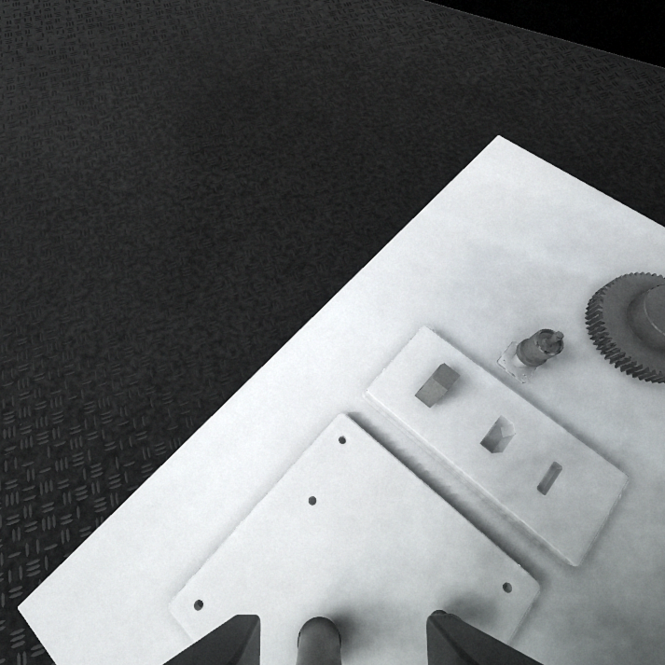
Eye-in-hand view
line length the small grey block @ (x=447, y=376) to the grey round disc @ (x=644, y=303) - 11 centimetres.
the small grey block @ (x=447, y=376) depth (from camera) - 15 centimetres.
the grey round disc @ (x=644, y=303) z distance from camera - 18 centimetres.
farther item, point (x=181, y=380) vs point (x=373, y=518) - Point (x=181, y=380).
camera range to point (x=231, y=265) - 21 centimetres.
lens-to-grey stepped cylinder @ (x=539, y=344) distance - 16 centimetres.
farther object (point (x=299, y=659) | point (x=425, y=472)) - Point (x=425, y=472).
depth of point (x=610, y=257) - 21 centimetres.
